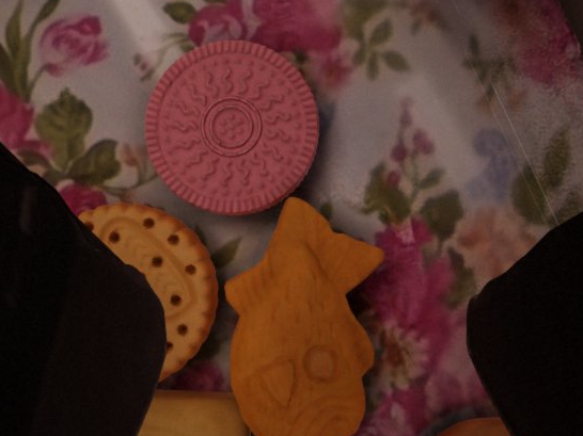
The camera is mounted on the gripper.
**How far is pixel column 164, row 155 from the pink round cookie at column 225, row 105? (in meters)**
0.020

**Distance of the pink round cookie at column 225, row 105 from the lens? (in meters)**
0.137

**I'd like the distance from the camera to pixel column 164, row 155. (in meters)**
0.137

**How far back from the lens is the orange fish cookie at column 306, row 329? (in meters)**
0.125

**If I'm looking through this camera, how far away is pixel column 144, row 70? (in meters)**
0.147

